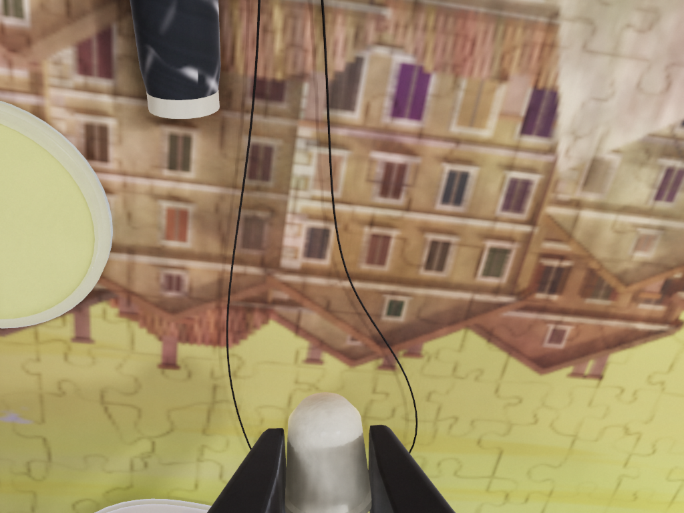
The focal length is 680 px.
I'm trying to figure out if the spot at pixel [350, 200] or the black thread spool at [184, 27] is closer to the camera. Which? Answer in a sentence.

The black thread spool at [184, 27] is closest.

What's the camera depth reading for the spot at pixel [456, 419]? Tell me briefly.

Approximately 0.162 m.

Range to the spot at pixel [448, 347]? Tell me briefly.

0.151 m or so.

